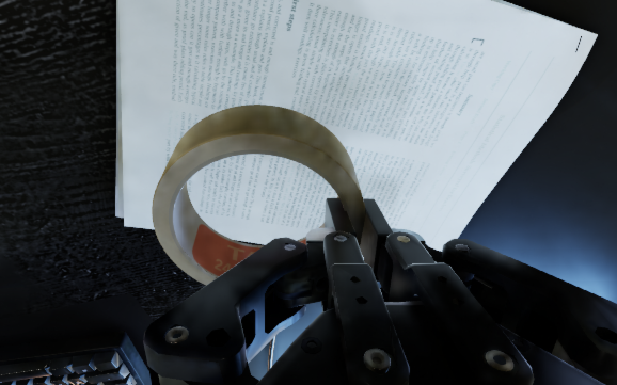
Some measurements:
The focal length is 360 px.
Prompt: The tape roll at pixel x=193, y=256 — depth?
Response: Roughly 171 mm

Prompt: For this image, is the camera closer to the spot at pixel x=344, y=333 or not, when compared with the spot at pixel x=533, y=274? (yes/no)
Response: Yes

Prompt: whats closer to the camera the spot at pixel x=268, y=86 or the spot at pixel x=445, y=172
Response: The spot at pixel x=268, y=86

